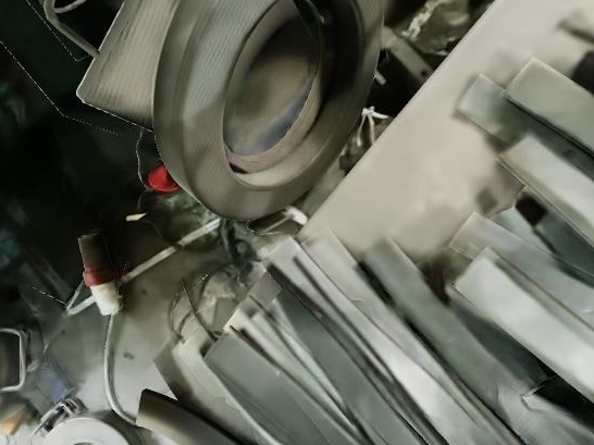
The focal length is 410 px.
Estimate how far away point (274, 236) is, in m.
1.010
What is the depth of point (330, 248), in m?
0.302
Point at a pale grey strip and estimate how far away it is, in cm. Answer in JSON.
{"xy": [569, 349], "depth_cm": 21.6}
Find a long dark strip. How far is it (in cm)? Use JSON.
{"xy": [196, 428], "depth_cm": 28.1}
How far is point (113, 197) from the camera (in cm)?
106.4
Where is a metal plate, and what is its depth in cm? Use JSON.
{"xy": [128, 35], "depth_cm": 50.8}
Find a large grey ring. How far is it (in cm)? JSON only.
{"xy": [195, 73], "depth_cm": 53.9}
